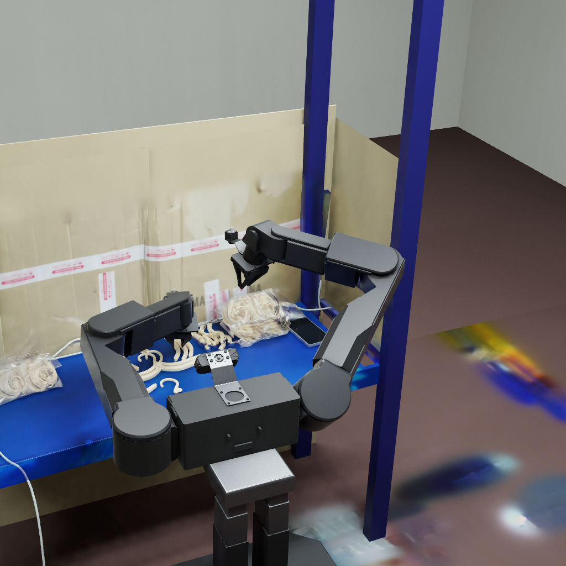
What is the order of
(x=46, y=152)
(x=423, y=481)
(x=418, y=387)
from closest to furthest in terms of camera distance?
1. (x=46, y=152)
2. (x=423, y=481)
3. (x=418, y=387)

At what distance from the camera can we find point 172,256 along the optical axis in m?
2.725

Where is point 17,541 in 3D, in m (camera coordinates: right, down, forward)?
(-0.771, 0.752, 2.905)

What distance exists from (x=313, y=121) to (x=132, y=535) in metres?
1.316

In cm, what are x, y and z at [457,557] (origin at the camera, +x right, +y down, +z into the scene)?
(51.0, 80.0, 291.0)

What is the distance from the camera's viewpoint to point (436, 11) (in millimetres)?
2237

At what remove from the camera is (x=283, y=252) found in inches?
94.73

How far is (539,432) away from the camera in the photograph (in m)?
3.464

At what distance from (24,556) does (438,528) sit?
4.007ft

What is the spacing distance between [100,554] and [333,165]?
4.288ft

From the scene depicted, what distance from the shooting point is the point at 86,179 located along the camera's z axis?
8.285 feet

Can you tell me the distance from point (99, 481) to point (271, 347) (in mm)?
736

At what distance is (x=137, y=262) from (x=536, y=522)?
1.453 metres

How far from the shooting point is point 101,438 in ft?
7.789

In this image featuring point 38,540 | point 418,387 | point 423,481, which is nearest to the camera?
point 38,540

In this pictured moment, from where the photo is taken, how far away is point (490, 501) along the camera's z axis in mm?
3136

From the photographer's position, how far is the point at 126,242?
266.0 centimetres

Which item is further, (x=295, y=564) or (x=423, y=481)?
(x=423, y=481)

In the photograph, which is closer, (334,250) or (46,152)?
(334,250)

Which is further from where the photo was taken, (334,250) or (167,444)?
(334,250)

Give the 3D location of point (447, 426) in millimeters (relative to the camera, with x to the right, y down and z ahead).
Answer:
(575, 500, 3477)

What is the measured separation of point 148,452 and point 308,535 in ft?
3.647

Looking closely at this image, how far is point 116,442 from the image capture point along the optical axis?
78.92 inches
